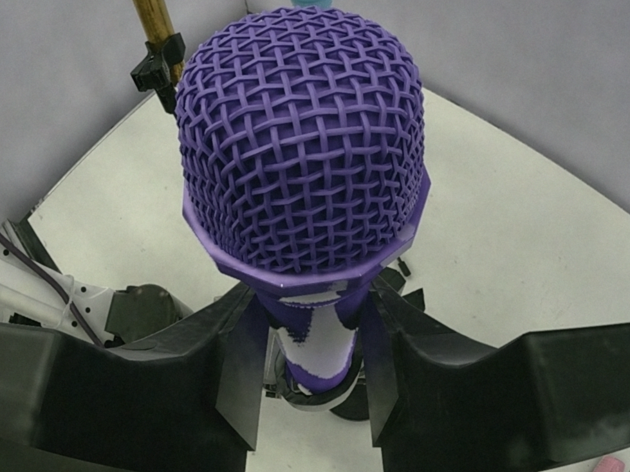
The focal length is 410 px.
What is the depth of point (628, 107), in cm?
47.3
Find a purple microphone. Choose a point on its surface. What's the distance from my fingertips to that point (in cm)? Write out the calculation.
Where the fingertips would meet: pixel (313, 266), depth ≈ 14.2 cm
Purple microphone: pixel (316, 98), depth ≈ 5.0 cm
Forward = object depth − fingertip depth = 5.0 − 14.2 = -9.2 cm
Right of the fingertips ≈ 0.5 cm
Down from the fingertips ≈ -2.8 cm
Total distance = √(forward² + right² + down²) = √((-9.2)² + 0.5² + (-2.8)²) = 9.6 cm
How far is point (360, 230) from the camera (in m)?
0.066
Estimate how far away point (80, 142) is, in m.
0.758
